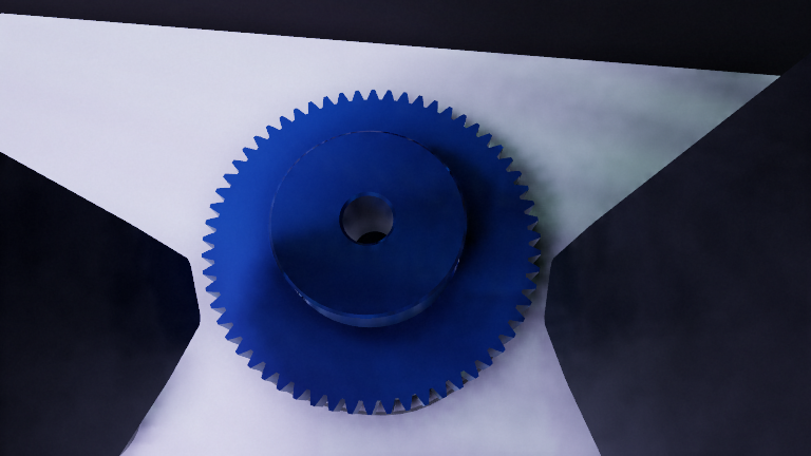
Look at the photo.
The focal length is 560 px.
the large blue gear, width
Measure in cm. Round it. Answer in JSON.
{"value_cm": 6}
